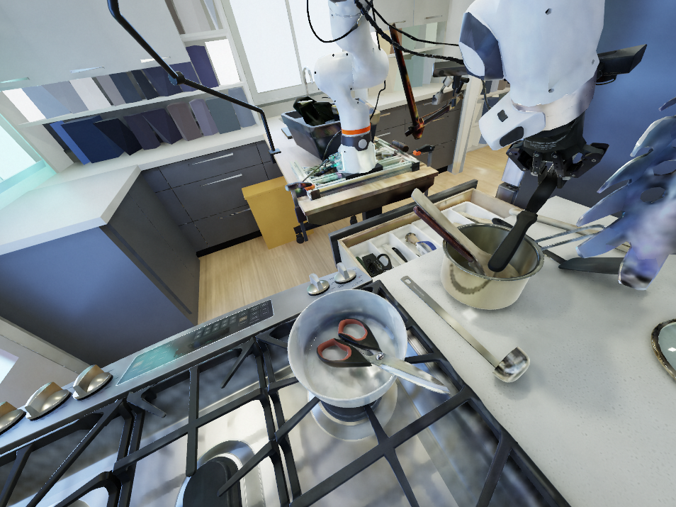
camera-to-silver saucepan seen at (485, 292) distance: 0.43 m
the cast iron stove grate seen at (521, 458) distance from viewpoint: 0.27 m
camera depth of the spot at pixel (394, 233): 0.90 m
the spot at pixel (532, 42) depth: 0.25 m
distance camera to the spot at pixel (619, 422): 0.31 m
camera proximity the spot at pixel (225, 479) vs the spot at pixel (305, 219): the spot at pixel (225, 479)
measured depth of the spot at pixel (324, 452): 0.37 m
the spot at pixel (404, 237) z distance from camera: 0.93 m
